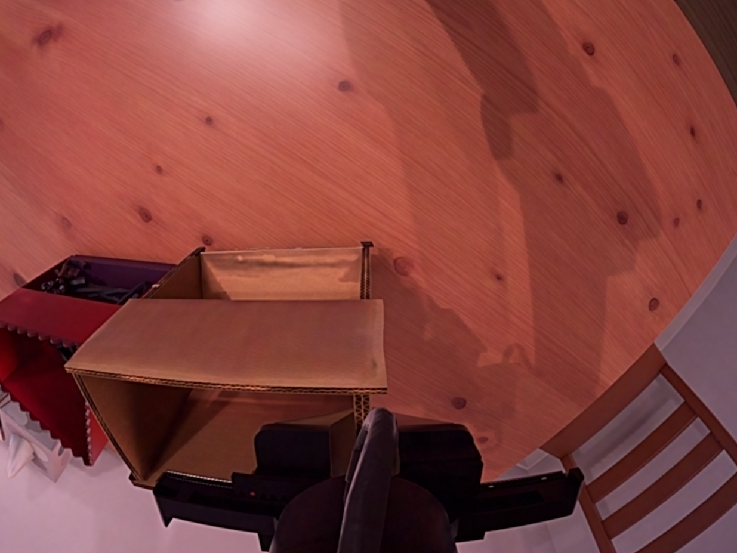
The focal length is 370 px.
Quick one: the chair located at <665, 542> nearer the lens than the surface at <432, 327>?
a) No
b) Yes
a
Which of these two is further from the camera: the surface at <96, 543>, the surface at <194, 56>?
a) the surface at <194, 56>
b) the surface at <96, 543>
b
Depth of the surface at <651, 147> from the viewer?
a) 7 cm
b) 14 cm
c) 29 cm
c
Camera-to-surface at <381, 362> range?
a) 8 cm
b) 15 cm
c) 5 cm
b
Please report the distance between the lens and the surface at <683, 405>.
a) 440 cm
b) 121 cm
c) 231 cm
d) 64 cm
d
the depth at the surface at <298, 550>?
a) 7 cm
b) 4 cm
a
